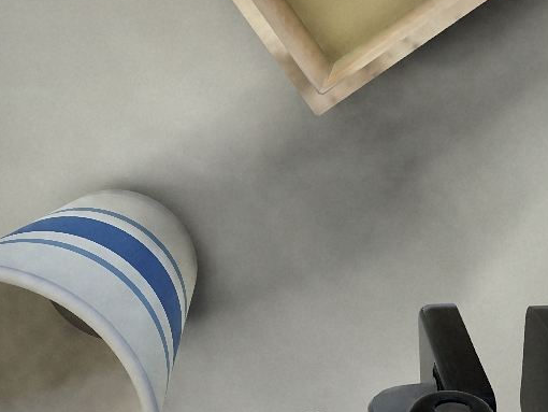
Distance from the end of the fingers to the spot at pixel (208, 246), please. I need it in cm. Digits only. 18.3
In gripper-forward terms, how far away is the spot at pixel (475, 309) from the tips? I need it in cm. Digits only. 15.6
